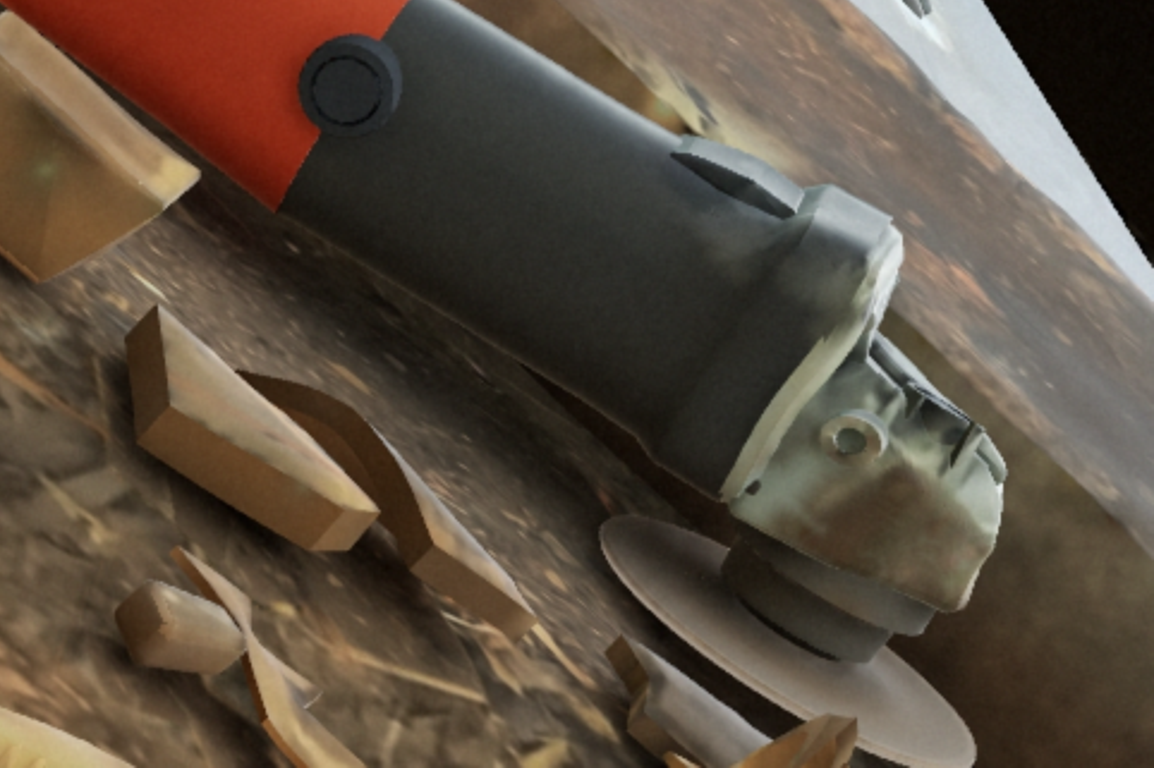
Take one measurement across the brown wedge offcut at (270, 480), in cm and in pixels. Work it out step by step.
Physical size ≈ 5.7 cm
Opposite edges: (127, 355), (349, 549)
Size in the image = √((349 - 127)² + (549 - 355)²) = 295 px
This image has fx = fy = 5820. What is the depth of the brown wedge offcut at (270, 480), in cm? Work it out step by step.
Depth = focal length · physical size / size in the image = 5820 · 5.7 / 295 = 112.5 cm
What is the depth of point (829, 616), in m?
1.227
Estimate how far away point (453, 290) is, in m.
1.226
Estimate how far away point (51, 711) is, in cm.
94.9
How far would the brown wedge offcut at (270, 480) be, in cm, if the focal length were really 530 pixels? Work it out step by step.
Depth = focal length · physical size / size in the image = 530 · 5.7 / 295 = 10.2 cm
